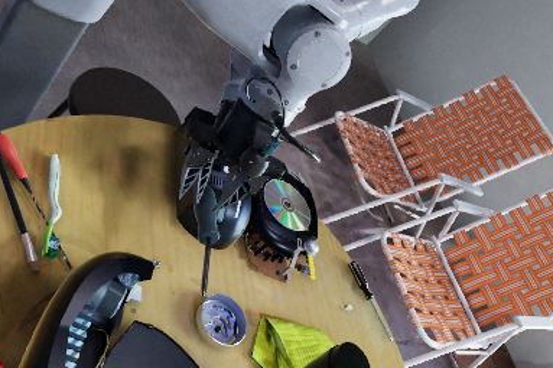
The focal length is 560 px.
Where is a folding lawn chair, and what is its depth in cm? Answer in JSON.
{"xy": [526, 276], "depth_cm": 225.9}
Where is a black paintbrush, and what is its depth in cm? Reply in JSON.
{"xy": [26, 241], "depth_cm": 77.7}
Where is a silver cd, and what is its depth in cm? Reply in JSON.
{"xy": [277, 199], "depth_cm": 110.9}
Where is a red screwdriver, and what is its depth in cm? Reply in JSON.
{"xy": [12, 155], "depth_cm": 83.8}
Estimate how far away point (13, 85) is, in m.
1.05
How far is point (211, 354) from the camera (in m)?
0.87
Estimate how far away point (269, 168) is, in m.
0.72
